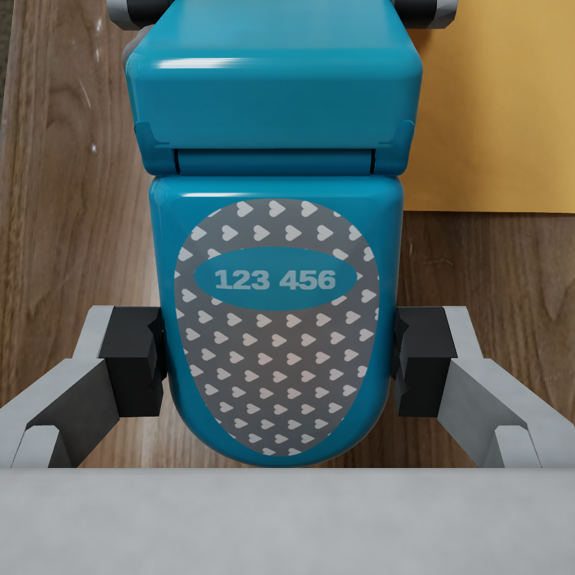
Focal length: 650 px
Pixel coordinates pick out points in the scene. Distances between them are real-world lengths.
[INFO] Euclidean distance the spot at pixel (284, 53) to the spot at pixel (267, 205): 1 inch
[INFO] measured depth of the spot at pixel (248, 559): 3 inches
[INFO] the spot at pixel (267, 205) vs the spot at pixel (391, 547) nearer: The spot at pixel (391, 547)
[INFO] distance from camera to the blue rounded box at (225, 102): 4 inches
[INFO] lens-to-spot at pixel (284, 53) distance: 4 inches
[INFO] the spot at pixel (10, 102) distance to camera: 18 inches
[INFO] the spot at pixel (331, 79) depth: 4 inches
